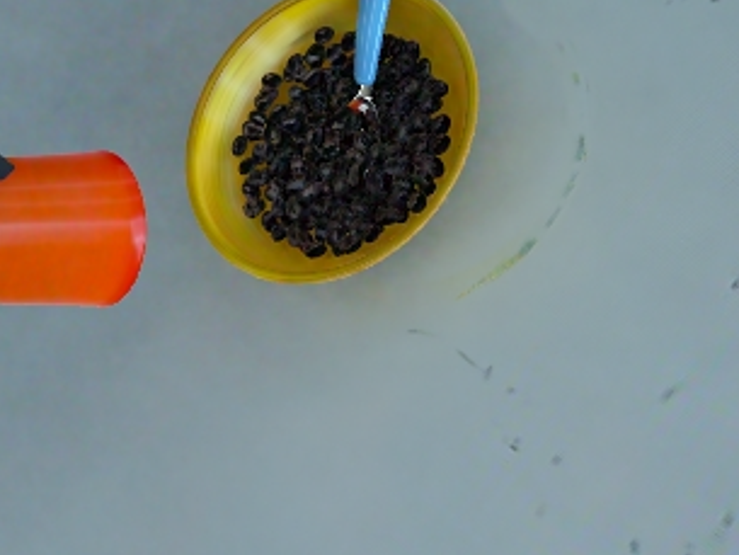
- Give the depth of the yellow bowl @ (221, 185) relative to the camera. Roughly is fine.
- about 58 cm
- Give the depth of the coffee beans @ (333, 175) relative to the camera. Roughly is fine.
- about 57 cm
- Give the depth of the spot at (216, 52) relative to the camera. Roughly is fine.
- about 66 cm
- Give the depth of the spot at (662, 195) relative to the camera. Roughly is fine.
- about 52 cm
- Give the depth of the spot at (282, 490) relative to the camera. Roughly is fine.
- about 56 cm
